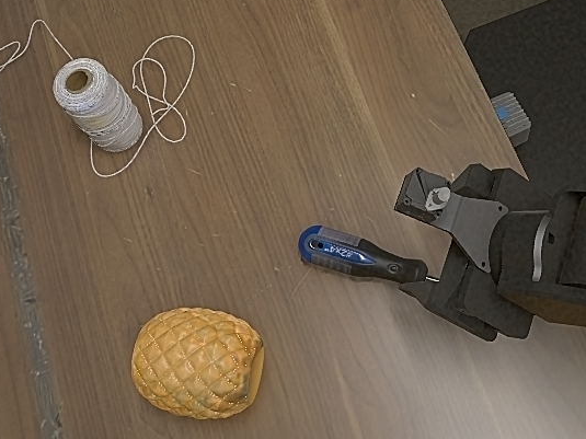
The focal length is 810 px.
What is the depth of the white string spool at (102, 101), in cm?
71.5
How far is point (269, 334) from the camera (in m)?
0.703
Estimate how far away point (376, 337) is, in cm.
69.0
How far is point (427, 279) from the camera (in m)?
0.687
